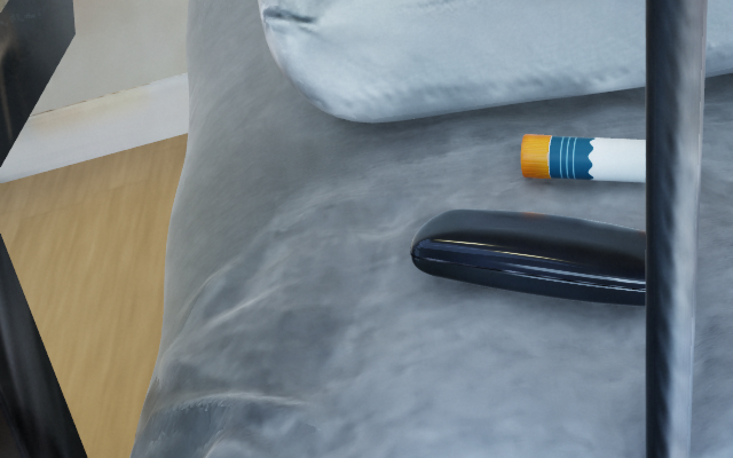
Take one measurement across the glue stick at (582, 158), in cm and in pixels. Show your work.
Physical span: about 2.6 cm
Edge pixels: (582, 179), (584, 137)
Apparent span = sqrt((584 - 582)^2 + (179 - 137)^2) = 42 px
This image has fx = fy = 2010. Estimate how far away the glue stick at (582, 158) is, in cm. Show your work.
Distance = focal length * physical span / apparent span = 2010 * 2.6 / 42 = 124.4 cm
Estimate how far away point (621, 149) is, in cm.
124.3
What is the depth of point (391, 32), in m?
1.312
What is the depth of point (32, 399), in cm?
117.3
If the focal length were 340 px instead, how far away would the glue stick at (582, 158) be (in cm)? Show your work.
Distance = focal length * physical span / apparent span = 340 * 2.6 / 42 = 21.0 cm
